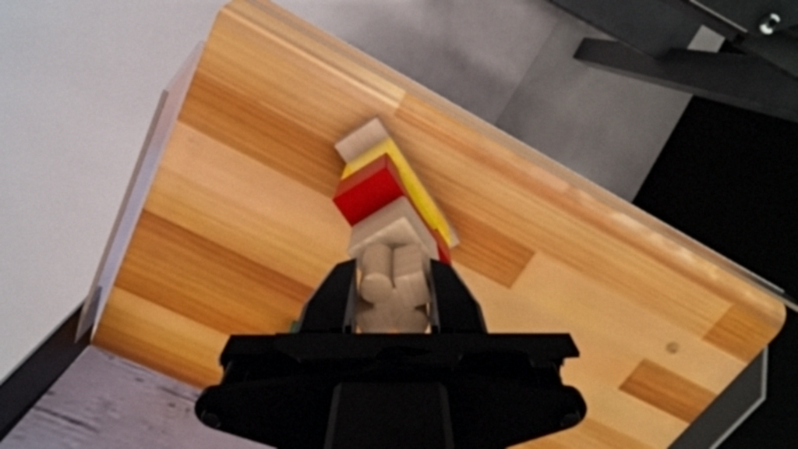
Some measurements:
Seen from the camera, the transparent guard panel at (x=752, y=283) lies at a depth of 305 mm.
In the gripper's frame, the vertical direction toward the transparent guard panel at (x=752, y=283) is down.
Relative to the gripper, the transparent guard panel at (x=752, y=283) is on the right.
